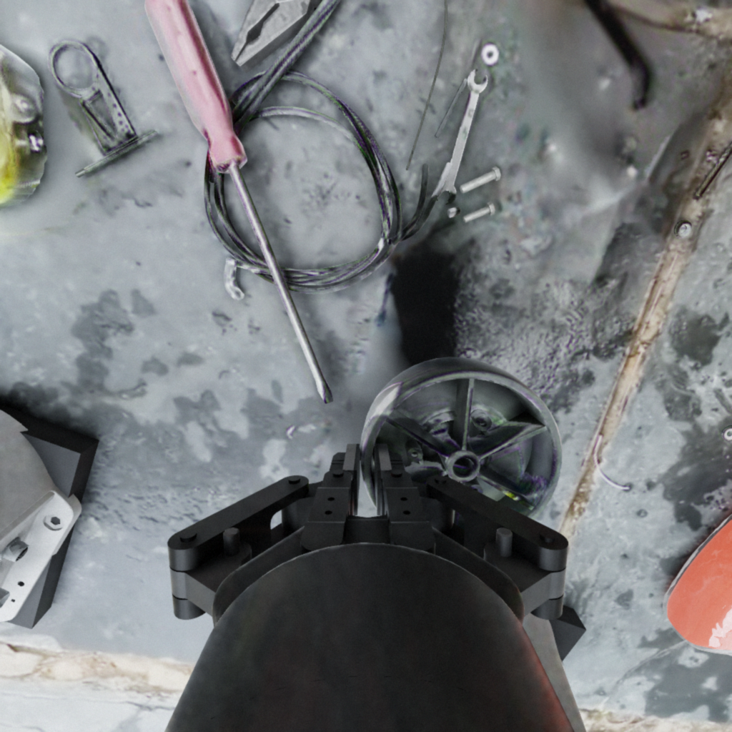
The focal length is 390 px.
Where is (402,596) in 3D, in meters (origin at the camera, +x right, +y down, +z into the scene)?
(0.006, 0.039, 0.066)

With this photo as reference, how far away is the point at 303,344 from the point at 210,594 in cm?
20.5

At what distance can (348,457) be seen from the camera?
0.19 metres

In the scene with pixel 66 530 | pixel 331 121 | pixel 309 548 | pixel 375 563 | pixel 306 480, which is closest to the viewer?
pixel 375 563

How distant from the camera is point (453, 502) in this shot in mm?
149

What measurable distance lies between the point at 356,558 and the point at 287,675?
0.02m

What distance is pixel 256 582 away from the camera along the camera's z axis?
80mm

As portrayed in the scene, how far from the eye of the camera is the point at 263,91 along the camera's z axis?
261 millimetres

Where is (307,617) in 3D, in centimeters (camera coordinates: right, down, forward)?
(-0.9, 4.0, 6.3)

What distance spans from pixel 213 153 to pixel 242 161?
0.02 metres

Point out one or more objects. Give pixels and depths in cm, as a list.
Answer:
- long pink handled screwdriver (183, 65): 24.0 cm
- cable coil (273, 75): 26.2 cm
- open end wrench (457, 150): 28.5 cm
- small metal bracket (99, 88): 26.9 cm

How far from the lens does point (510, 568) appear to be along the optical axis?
0.12m

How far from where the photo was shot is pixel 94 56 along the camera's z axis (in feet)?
0.87

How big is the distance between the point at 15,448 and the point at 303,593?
0.36m

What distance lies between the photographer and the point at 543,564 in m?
0.12

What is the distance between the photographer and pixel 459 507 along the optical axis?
0.15 m

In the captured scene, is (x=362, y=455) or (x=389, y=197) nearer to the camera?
(x=362, y=455)
